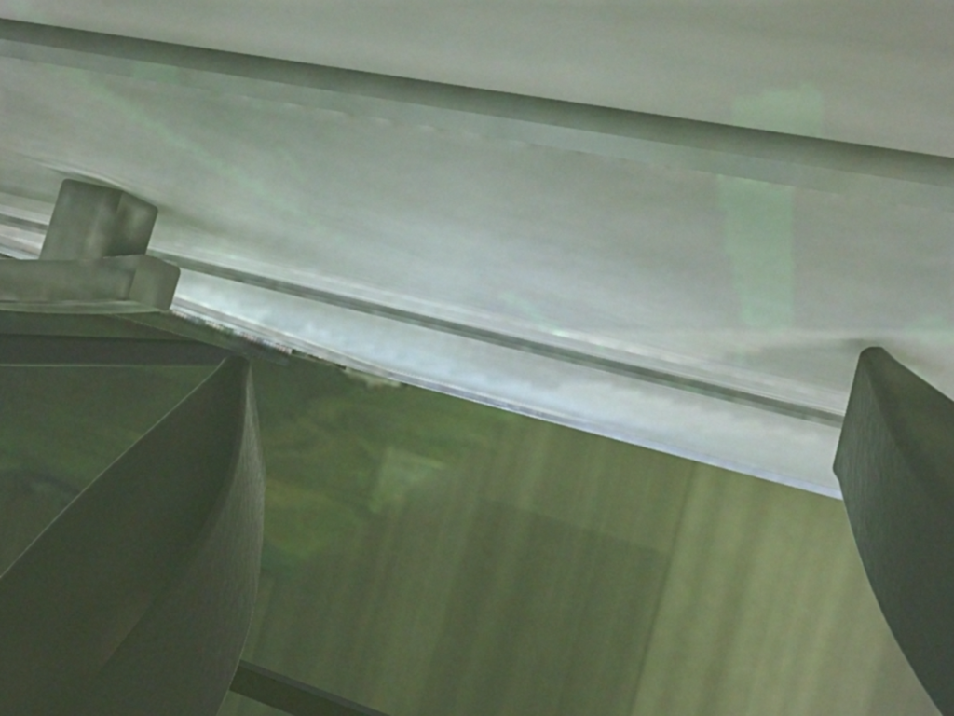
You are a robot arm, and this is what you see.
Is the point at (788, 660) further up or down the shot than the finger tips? In the shot, the point at (788, 660) appears further down.
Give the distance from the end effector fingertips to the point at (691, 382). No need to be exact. Straight-line range from the fingertips to the point at (691, 382): 5 inches.
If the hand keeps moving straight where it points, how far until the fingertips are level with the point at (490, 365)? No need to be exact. Measured along the approach axis, the fingertips are short of the point at (490, 365) by 10 inches.
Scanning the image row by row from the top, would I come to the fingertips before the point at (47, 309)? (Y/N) N.
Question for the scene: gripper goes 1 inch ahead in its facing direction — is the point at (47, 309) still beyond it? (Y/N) Y
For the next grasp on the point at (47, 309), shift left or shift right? Measured against the claw, the point at (47, 309) lies left.
